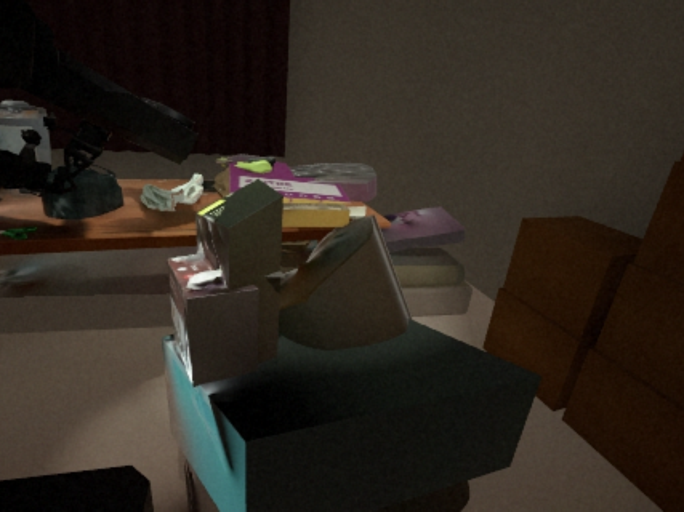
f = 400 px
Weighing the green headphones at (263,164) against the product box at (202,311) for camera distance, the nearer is the product box.
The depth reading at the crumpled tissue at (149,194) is forty-nine inches.
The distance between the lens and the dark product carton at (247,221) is thirty-two inches.
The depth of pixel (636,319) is sixty inches.
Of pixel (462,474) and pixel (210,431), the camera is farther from pixel (462,474).
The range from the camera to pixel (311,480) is thirty-four inches.
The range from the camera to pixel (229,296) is thirty-three inches.
